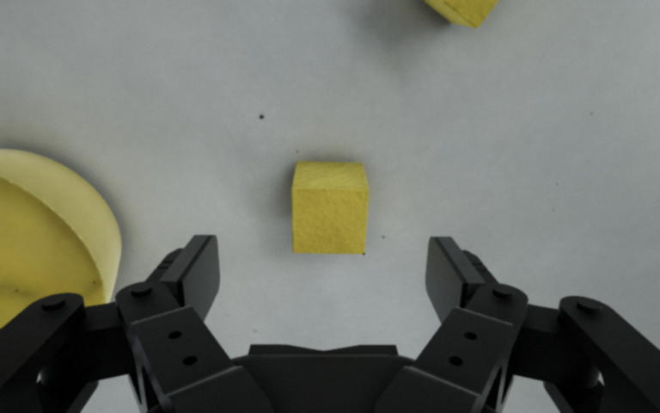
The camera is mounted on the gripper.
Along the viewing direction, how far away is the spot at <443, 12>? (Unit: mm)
179 mm from the camera.
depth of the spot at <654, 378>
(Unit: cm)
It's roughly 7.9 cm from the lens.
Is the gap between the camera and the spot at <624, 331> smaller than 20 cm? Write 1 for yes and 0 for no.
1
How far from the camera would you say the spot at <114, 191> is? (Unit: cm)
That's 22.4 cm.
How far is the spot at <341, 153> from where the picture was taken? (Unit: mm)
217 mm, roughly.
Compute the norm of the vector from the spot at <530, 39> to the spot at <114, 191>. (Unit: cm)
Roughly 21.9 cm.
